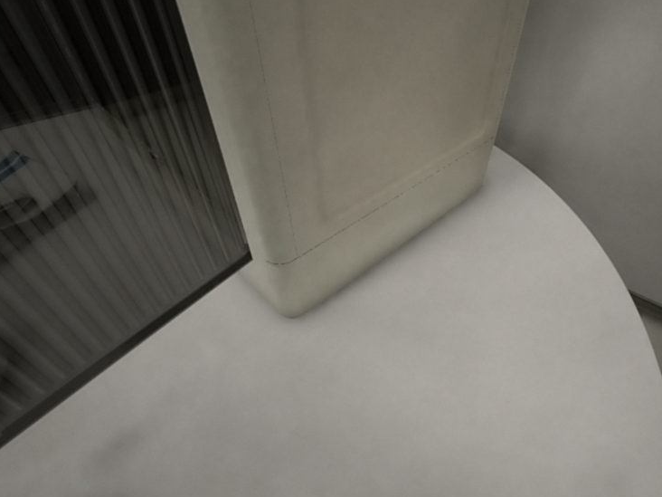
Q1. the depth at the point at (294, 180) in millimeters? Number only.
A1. 254

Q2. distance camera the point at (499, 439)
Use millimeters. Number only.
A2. 248

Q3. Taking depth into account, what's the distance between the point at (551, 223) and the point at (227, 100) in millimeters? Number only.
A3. 356

